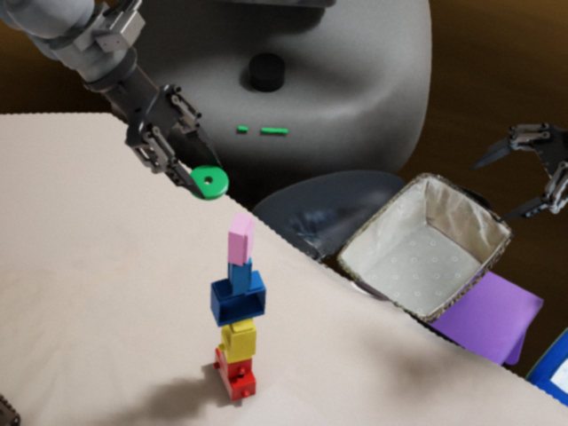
Operator: What distance separates the hollow blue toy @ (229, 307) from the camera, in m? Just the number.
Robot: 2.11
Operator: What distance separates the red rectangular block @ (237, 390) from the camera, in m? Just the number.
Robot: 2.21
Operator: What distance separates the surface at (406, 189) from the camera, in m? Just the number.
Robot: 2.54
Operator: What distance separates the green disc @ (211, 174) from the camera, in m? Just the number.
Robot: 1.94
Operator: What distance separates the large yellow toy brick @ (236, 331) from the camera, in m? Just the number.
Robot: 2.10
Operator: What distance separates the blue toy brick @ (233, 272) from the camera, in m? Just the number.
Robot: 2.02
